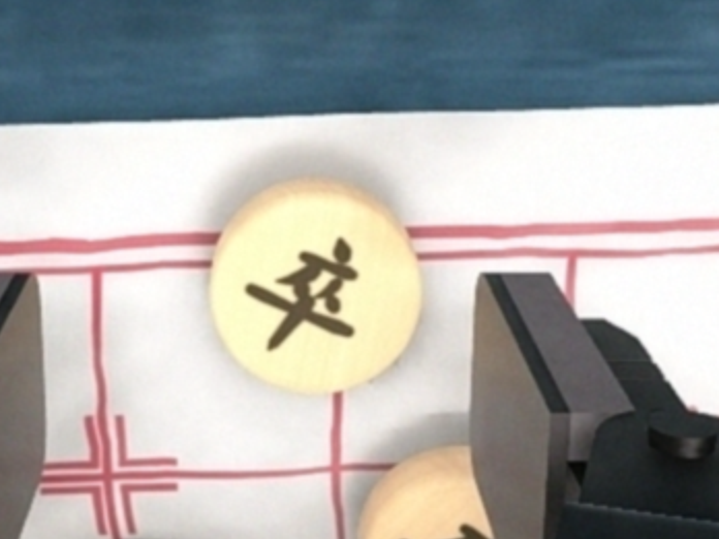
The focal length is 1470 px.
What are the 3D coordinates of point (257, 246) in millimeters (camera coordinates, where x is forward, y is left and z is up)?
(171, 12, 3)

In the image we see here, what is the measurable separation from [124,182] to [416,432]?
0.049 m

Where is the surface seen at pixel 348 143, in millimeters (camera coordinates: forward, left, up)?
(178, 1, 15)

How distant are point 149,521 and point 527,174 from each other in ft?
0.218

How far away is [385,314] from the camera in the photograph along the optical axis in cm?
17.5

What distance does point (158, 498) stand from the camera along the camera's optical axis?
7.51 inches

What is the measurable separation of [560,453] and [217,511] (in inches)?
3.41

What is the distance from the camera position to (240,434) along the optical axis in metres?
0.189

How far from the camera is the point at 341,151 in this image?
17.8cm

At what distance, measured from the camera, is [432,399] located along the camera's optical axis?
189mm

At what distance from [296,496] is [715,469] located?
9.7 centimetres

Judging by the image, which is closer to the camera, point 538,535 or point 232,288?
point 538,535

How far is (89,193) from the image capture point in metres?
0.177

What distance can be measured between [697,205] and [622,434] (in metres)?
0.081

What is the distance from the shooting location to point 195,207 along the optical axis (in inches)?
7.05

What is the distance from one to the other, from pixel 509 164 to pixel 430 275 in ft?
0.056

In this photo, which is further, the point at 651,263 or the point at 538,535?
the point at 651,263

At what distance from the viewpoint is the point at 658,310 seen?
0.187 m

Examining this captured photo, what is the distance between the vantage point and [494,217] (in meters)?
0.181

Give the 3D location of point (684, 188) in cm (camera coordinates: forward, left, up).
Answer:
(18.1, -4.0, 1.0)
